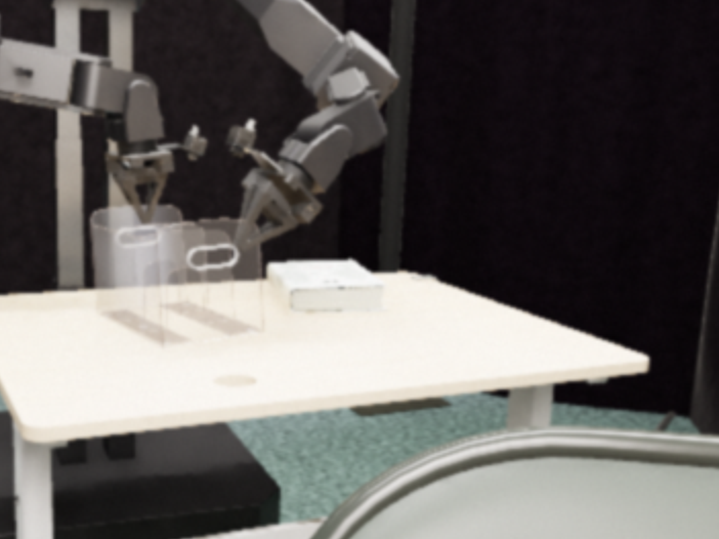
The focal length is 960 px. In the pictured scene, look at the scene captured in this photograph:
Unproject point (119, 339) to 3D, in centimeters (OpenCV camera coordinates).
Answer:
(-31.3, 9.1, 123.0)

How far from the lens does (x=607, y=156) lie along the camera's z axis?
2.948 m

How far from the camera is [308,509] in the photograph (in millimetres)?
2238

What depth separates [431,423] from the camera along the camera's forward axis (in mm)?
2878

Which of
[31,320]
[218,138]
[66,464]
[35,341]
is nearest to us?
[35,341]

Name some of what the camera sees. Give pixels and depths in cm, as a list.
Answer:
- white hardcover book (334, 296): 144.0 cm

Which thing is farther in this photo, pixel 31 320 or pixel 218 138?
pixel 218 138

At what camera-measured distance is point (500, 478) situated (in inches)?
22.65

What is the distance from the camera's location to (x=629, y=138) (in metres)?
2.939

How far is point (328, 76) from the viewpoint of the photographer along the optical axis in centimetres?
136.9

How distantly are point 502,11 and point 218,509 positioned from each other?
1905 mm

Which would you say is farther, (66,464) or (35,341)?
(66,464)

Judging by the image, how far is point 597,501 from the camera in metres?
0.567

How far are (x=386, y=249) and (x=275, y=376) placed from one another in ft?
6.211

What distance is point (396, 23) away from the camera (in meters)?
2.866

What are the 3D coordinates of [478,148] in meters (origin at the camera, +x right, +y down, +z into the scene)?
(0.367, -0.378, 3.076)

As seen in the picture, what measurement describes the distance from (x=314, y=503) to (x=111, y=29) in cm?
119.8

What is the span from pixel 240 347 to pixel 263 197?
0.651 feet
